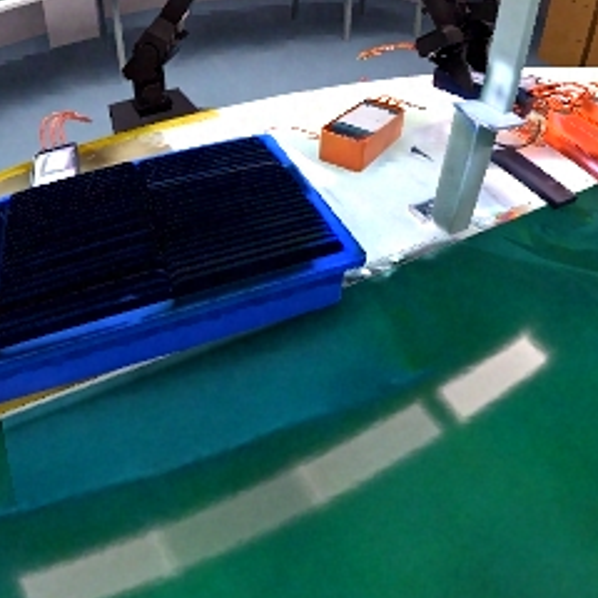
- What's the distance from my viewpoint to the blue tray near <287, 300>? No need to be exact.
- Roughly 16 in
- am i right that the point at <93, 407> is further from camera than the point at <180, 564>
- Yes
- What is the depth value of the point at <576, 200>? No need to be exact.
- Roughly 23 in
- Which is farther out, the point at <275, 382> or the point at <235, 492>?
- The point at <275, 382>
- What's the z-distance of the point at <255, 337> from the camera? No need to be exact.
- Roughly 16 in
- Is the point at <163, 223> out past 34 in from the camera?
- No
